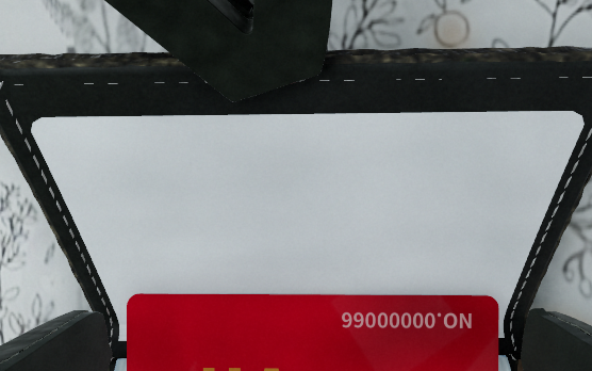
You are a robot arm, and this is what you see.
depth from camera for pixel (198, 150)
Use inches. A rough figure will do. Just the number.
3

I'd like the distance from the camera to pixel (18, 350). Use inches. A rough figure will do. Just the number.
3

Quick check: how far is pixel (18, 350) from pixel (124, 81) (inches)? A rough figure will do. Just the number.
2

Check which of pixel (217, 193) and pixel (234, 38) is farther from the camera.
pixel (217, 193)

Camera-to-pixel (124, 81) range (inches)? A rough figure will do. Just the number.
3

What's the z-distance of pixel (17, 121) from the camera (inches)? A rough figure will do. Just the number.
3

